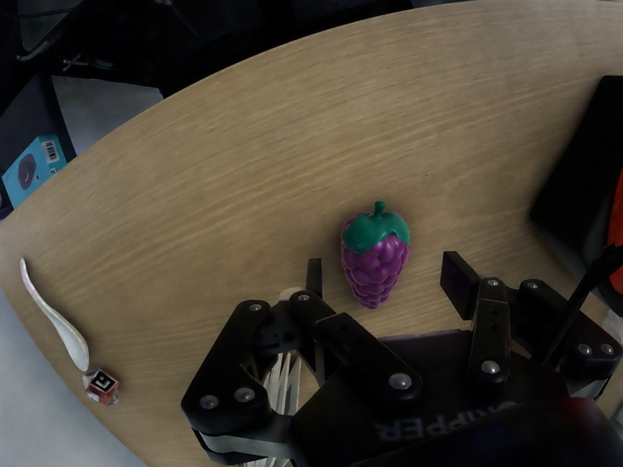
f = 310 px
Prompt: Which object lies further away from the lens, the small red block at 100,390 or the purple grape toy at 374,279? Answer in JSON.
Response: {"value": "small red block"}

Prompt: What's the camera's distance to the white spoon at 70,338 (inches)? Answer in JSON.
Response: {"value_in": 10.1}

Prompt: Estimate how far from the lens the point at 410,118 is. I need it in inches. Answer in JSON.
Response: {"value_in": 7.3}

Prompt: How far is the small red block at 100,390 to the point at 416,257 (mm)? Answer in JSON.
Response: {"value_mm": 353}

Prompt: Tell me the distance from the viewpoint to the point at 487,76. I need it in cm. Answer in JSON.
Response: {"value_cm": 17.1}

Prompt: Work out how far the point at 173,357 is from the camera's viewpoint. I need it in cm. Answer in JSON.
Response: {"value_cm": 26.2}

